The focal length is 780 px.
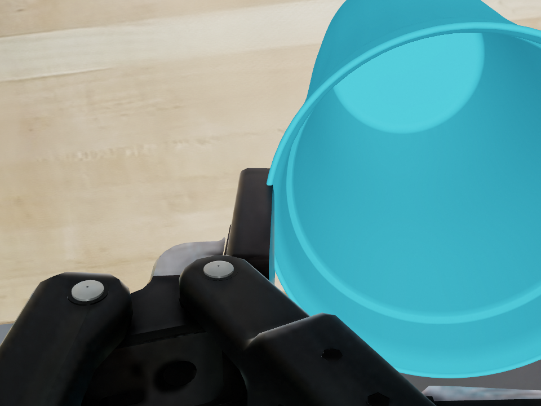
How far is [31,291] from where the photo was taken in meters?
0.551

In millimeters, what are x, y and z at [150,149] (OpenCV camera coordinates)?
(-77, -35, 504)

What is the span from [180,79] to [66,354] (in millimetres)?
398

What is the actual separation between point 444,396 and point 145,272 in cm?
46.2

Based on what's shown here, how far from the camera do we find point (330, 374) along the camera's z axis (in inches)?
3.46

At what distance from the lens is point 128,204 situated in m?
0.522

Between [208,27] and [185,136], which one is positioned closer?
[208,27]

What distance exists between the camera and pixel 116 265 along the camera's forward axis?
543 millimetres

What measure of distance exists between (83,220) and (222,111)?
0.401ft

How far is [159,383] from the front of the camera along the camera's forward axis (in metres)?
0.115

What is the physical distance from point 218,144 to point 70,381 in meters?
0.413

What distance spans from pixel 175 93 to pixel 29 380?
405 millimetres

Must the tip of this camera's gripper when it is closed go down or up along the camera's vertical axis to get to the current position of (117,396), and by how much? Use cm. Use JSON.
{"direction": "down", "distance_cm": 2.9}

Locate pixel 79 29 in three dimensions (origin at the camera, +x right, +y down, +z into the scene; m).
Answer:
(-0.114, -0.103, 0.470)

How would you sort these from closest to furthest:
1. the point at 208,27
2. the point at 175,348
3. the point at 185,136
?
the point at 175,348
the point at 208,27
the point at 185,136

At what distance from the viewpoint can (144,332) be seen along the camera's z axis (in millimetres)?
111

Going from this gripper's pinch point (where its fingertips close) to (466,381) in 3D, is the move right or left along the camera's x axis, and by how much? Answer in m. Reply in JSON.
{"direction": "right", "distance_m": 0.432}

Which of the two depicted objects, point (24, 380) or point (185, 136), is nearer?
point (24, 380)

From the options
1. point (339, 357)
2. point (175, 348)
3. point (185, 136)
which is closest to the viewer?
point (339, 357)

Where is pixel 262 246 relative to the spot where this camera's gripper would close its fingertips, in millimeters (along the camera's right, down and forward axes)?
(-38, 9, -41)

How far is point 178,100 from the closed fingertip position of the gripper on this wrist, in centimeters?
34.1

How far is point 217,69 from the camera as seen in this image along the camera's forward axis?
481 mm

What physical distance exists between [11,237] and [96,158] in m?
0.085

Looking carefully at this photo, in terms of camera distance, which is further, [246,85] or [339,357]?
[246,85]

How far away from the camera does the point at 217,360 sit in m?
0.116

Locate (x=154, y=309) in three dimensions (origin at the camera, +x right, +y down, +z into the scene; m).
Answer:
(-0.017, 0.016, 0.116)

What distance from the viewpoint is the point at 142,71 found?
18.95 inches
